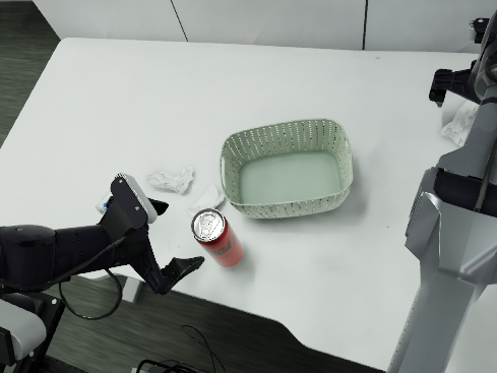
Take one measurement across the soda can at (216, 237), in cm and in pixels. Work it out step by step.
Actual size ≈ 5.4 cm
Edges: (202, 247), (231, 228)
Apparent size = √((231 - 202)² + (247 - 228)²) = 35 px
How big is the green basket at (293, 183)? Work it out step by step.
Actual size ≈ 22.0 cm
Edges: (220, 180), (352, 158)
Apparent size = √((352 - 220)² + (180 - 158)²) = 134 px
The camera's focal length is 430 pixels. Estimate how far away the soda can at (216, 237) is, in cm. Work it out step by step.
Depth = focal length × actual size / apparent size = 430 × 5.4 / 35 = 66.3 cm
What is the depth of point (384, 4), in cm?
77.3
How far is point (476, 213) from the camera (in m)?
0.38
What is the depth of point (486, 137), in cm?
42.2
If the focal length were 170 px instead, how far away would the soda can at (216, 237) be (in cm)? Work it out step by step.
Depth = focal length × actual size / apparent size = 170 × 5.4 / 35 = 26.2 cm
